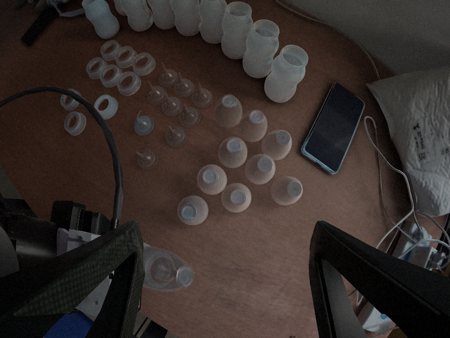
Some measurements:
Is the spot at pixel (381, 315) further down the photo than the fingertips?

Yes.

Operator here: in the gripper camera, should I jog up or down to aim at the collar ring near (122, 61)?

Up.

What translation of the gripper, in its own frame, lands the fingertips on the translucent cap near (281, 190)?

Right by 7.7 centimetres, down by 9.9 centimetres and forward by 19.8 centimetres.

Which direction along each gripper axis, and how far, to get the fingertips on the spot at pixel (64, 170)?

Left by 29.3 centimetres, down by 9.2 centimetres and forward by 24.5 centimetres.

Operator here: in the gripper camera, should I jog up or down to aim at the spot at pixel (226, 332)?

Down.

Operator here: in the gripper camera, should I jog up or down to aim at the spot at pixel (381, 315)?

Down.

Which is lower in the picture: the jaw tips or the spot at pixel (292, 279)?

The spot at pixel (292, 279).

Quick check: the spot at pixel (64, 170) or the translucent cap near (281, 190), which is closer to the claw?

The translucent cap near (281, 190).

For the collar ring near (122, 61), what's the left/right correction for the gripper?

Left by 18.7 centimetres.

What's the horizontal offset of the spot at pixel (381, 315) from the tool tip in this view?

Right by 28.0 centimetres.

